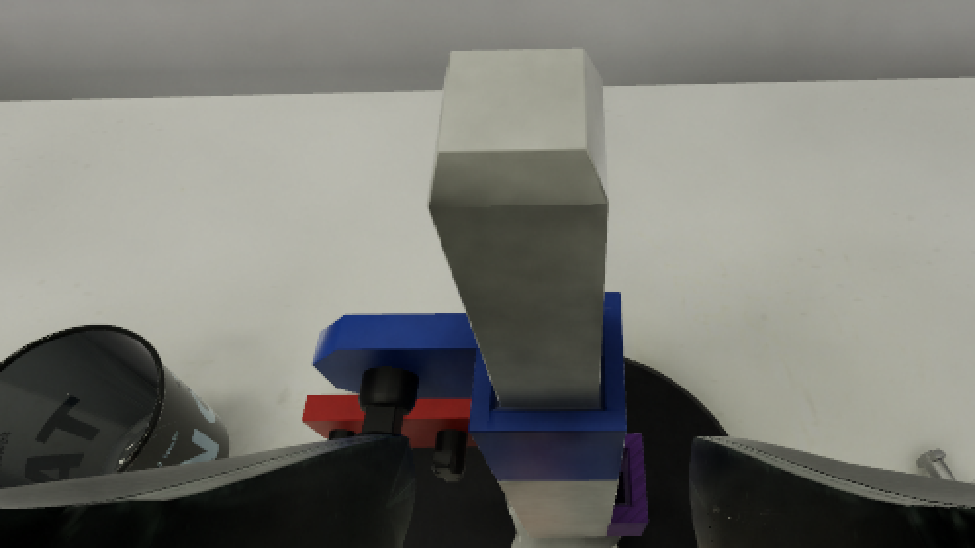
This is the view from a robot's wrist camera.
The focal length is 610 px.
| Wrist camera up/down from the gripper's centerline toward point [688, 527] | down |
| point [688, 527] approach-axis distance ahead of gripper | 5 inches |
| point [688, 527] L/R of the gripper | right |
